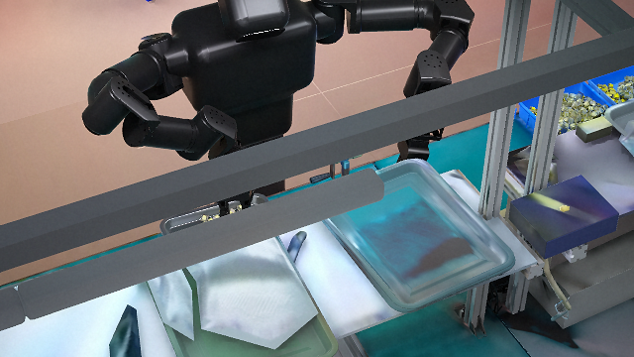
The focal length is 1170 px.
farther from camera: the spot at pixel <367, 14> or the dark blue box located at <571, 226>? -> spot at pixel <367, 14>
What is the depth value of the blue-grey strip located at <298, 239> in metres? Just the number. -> 2.44
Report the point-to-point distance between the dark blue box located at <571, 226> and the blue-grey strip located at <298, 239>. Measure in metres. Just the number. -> 0.56
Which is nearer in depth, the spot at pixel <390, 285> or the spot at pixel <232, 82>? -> spot at pixel <390, 285>
